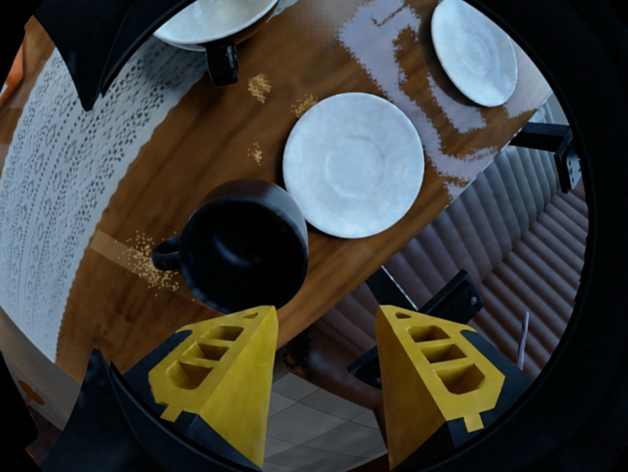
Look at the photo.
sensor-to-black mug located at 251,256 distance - 0.229 meters.
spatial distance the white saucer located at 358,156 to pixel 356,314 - 0.579 meters.
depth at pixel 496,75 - 0.195 meters.
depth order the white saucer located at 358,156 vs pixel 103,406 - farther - The white saucer located at 358,156.
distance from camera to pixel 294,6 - 0.159 meters.
